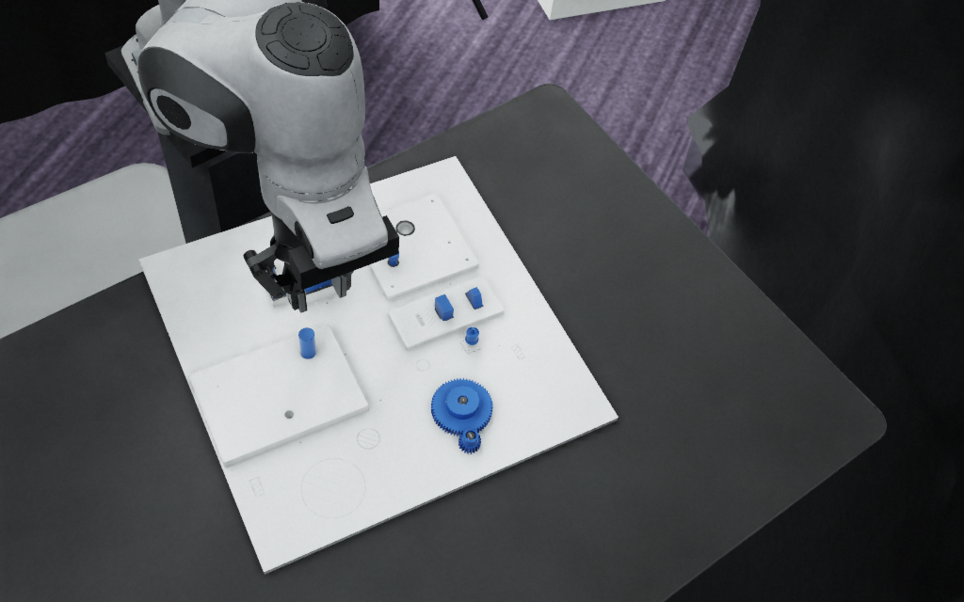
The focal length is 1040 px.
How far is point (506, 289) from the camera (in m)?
1.152
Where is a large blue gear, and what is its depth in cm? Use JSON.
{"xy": [474, 406], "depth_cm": 104.5}
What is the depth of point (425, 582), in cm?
97.1
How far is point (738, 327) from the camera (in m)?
1.159
